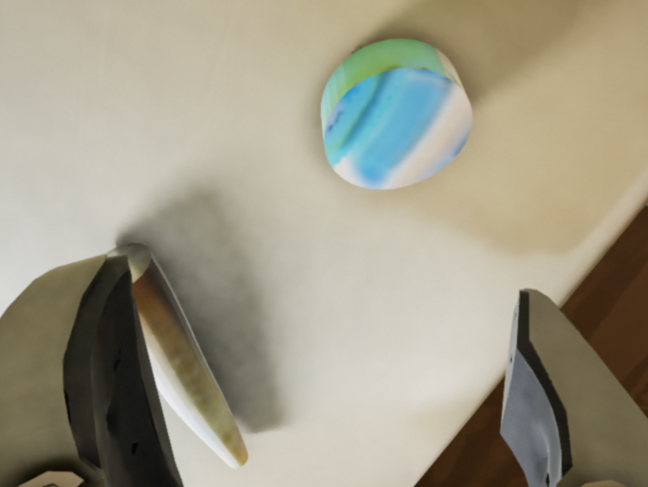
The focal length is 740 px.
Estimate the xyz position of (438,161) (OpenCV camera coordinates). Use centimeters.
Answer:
(2.5, -1.8, 16.3)

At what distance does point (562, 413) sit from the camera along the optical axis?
0.322 feet

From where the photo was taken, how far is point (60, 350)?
84 millimetres

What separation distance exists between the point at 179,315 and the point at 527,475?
115 mm

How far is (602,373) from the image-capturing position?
10.3 centimetres

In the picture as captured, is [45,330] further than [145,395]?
No

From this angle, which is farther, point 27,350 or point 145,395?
point 145,395

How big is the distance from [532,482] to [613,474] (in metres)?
0.02

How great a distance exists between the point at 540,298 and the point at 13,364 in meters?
0.08

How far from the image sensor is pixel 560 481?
9.0cm

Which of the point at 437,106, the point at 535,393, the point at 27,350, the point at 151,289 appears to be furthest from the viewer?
the point at 151,289

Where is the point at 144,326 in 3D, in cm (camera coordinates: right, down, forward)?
(-4.7, 2.2, 19.4)

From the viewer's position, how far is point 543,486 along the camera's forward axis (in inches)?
4.13

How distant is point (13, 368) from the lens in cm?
8.3

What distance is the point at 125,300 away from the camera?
0.10 metres

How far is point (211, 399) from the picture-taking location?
22.4 centimetres

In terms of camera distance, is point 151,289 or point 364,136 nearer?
point 364,136

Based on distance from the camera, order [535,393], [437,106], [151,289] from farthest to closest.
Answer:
[151,289]
[437,106]
[535,393]

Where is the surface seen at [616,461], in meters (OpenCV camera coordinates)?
(0.037, 0.027, 0.092)

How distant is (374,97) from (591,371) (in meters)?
0.07

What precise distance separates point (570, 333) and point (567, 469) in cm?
2.3

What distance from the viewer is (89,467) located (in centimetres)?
8.2

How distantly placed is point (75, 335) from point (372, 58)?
0.09 meters
